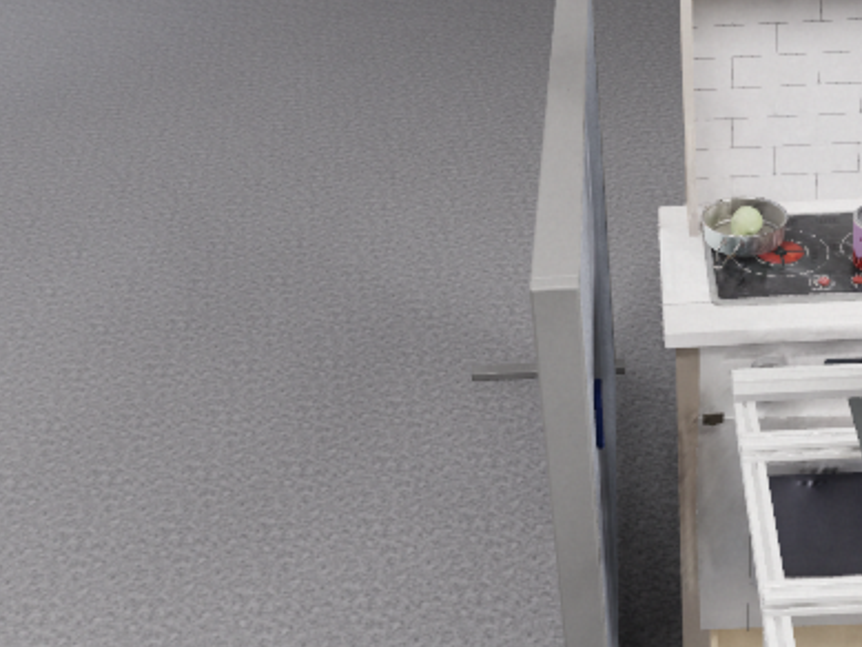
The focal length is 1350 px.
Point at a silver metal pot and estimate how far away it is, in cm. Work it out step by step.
Position in the image: (712, 222)
Edge pixels: (704, 239), (786, 211)
Apparent size = sqrt((786 - 704)^2 + (239 - 211)^2) = 87 px
Physical size: about 9.9 cm
Distance = focal length * physical size / apparent size = 1350 * 9.9 / 87 = 153.6 cm
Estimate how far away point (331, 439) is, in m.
2.325
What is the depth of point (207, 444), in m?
2.331
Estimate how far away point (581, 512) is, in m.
1.314
